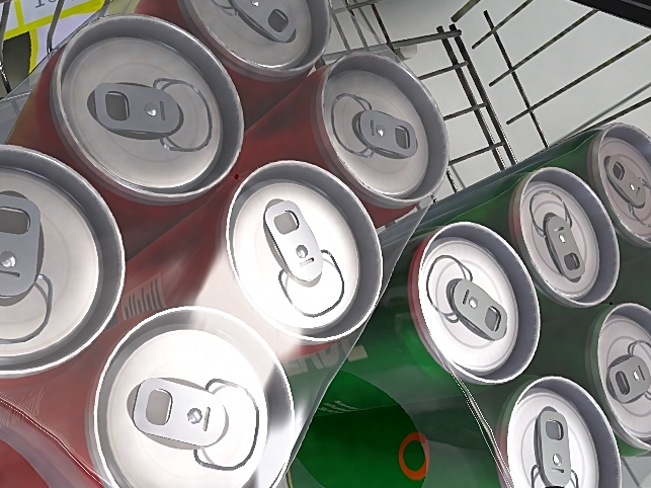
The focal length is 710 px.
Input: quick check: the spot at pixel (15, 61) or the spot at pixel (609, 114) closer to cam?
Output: the spot at pixel (15, 61)
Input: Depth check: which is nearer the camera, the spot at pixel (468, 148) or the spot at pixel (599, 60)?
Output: the spot at pixel (468, 148)
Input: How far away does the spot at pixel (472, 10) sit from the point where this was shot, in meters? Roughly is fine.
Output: 1.2 m
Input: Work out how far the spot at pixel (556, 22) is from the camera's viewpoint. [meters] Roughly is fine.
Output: 1.2 m
